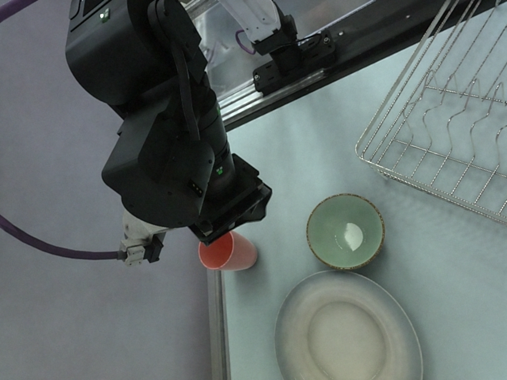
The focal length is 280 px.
Is the green bowl small enough across to fit a 30 cm opening?
yes

What is the Euclidean distance between the green bowl at x=360, y=226 and the silver wire dish rack at x=375, y=166 (centimeters)? Tell me briefly.
approx 12.2 cm

From the camera, how far is the green bowl (centimeters)? Tell me briefly.
48.6 cm or so.

